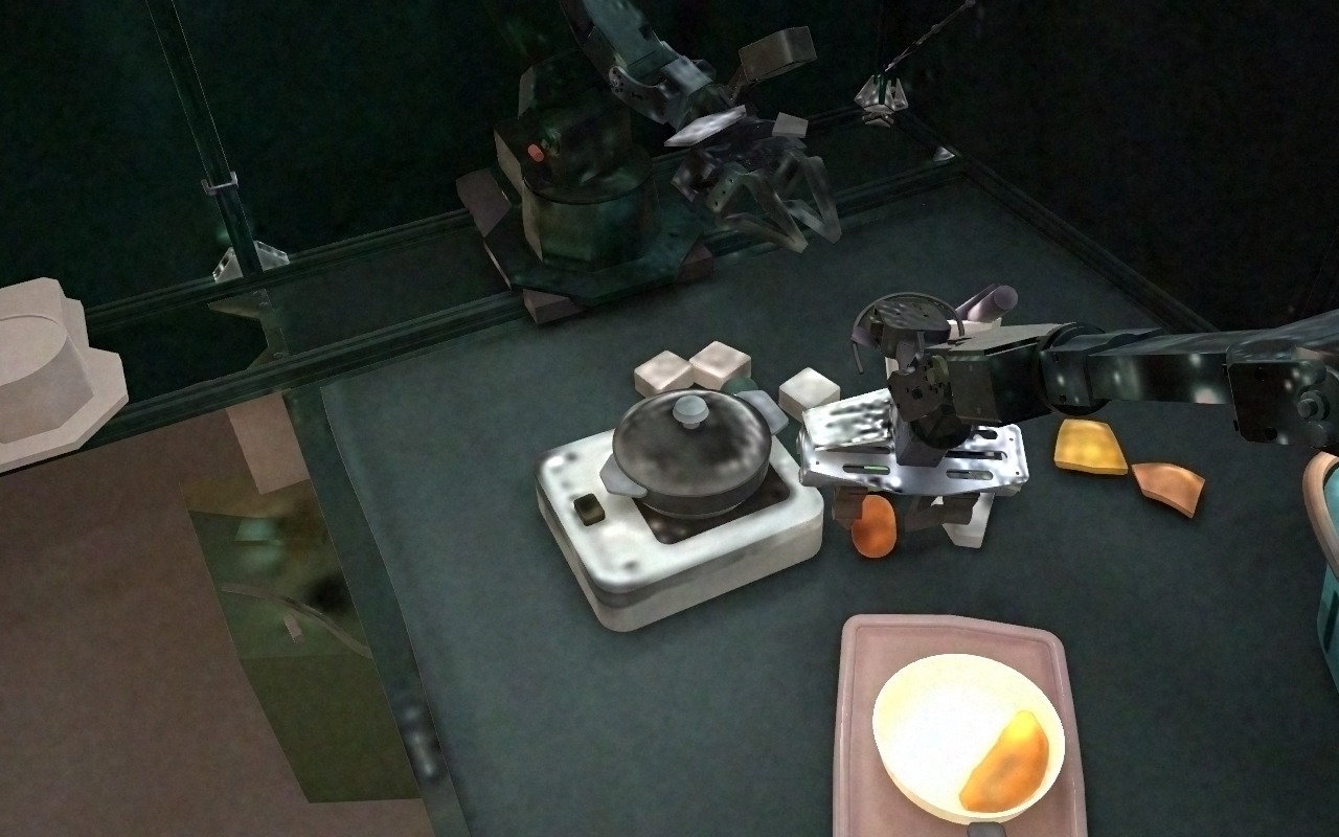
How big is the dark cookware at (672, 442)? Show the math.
True span ≈ 11.3 cm
Edges: (615, 442), (768, 442)
Span in the image = 768 - 615 = 153 px
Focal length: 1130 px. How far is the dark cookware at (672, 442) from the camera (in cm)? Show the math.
Distance = focal length · true span / span in the image = 1130 · 11.3 / 153 = 83.5 cm
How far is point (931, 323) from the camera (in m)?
0.771
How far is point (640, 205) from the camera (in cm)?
106.5
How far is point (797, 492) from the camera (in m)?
0.840
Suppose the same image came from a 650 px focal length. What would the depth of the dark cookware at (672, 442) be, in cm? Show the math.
Distance = focal length · true span / span in the image = 650 · 11.3 / 153 = 48.0 cm
